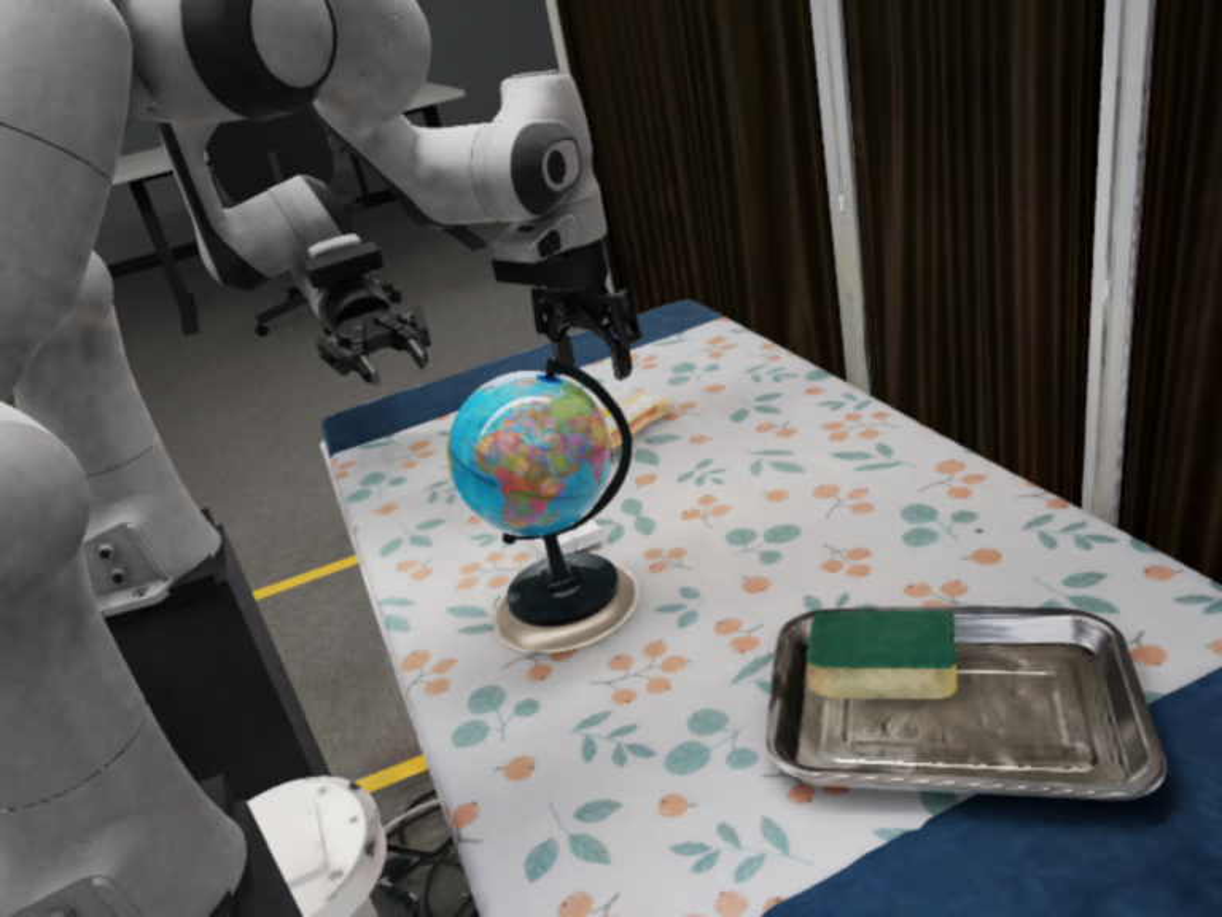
the blue globe near column 557, row 468 depth (from camera) (inches): 31.4
the green sponge near column 853, row 666 longest visible dimension (inches): 4.2
depth of the round metal plate near column 556, row 639 (inches): 34.5
